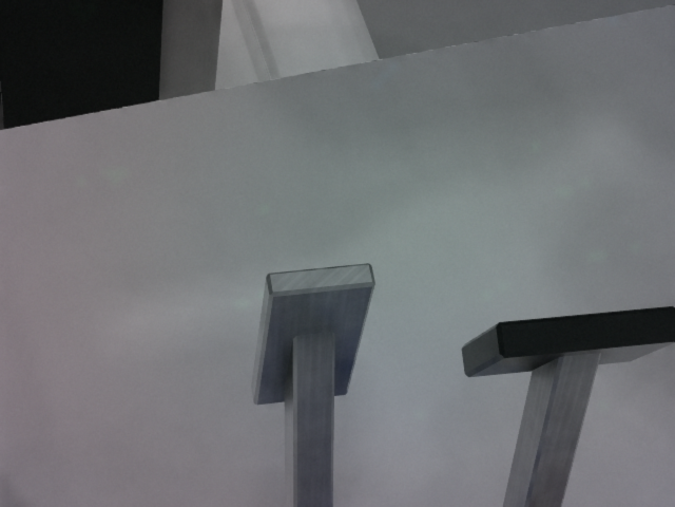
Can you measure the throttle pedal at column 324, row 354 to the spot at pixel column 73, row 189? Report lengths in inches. About 8.0 inches.
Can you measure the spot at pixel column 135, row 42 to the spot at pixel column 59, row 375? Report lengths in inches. About 16.8 inches.
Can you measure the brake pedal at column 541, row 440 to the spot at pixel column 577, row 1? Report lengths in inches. About 50.9 inches.
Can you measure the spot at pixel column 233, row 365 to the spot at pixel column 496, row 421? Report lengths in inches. About 3.4 inches.
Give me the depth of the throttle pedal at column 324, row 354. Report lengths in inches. About 15.5 inches.
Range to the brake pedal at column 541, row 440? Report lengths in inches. About 15.6 inches.
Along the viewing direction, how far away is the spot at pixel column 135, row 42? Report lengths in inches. About 36.5 inches.
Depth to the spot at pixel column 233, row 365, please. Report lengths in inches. About 21.3 inches.
